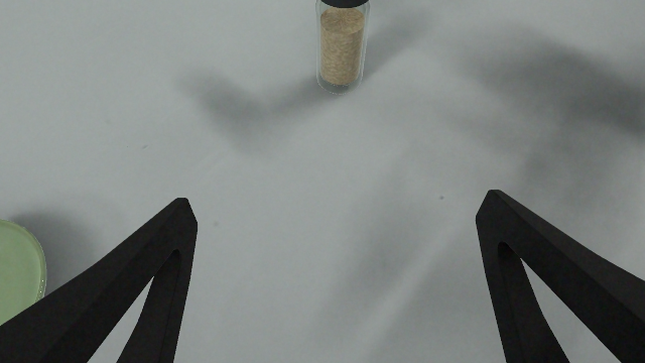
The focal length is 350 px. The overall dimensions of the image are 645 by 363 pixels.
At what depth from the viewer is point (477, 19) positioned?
335 millimetres

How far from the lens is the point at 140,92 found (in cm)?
28.9

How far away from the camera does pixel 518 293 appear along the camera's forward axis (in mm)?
92

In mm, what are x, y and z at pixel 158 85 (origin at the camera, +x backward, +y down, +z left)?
(-293, -82, 139)

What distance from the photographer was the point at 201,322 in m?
0.201

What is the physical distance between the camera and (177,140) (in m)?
0.265

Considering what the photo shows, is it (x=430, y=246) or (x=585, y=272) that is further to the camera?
(x=430, y=246)

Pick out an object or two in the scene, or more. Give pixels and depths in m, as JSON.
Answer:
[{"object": "seasoning shaker bottle", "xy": [335, 34], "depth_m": 0.236}]

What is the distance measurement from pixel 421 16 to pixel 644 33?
0.208m

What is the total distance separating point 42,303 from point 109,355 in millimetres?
166

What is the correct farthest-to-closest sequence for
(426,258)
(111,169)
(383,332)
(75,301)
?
(111,169) → (426,258) → (383,332) → (75,301)

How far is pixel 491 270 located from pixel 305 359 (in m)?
0.131

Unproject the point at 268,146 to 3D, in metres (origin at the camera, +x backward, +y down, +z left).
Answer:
(-0.262, -0.026, 0.041)

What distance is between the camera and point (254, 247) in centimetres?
22.3

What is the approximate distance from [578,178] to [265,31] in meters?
0.287

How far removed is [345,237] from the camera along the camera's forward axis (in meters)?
0.227

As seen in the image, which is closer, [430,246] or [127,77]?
[430,246]

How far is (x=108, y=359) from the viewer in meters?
0.192
